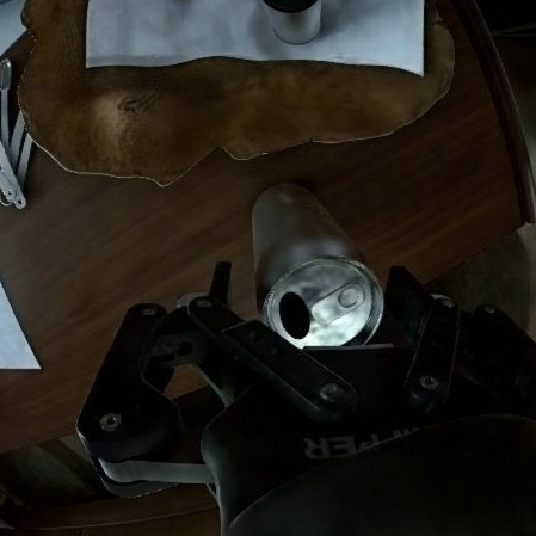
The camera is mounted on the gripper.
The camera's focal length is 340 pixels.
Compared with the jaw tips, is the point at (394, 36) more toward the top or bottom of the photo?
top

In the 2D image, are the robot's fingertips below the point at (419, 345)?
no

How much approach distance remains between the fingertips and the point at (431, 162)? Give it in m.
approx. 0.118 m

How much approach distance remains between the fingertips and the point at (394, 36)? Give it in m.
approx. 0.076 m

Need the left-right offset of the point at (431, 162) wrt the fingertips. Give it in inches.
right 5.1 in

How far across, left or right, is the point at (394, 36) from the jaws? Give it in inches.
right 2.8 in

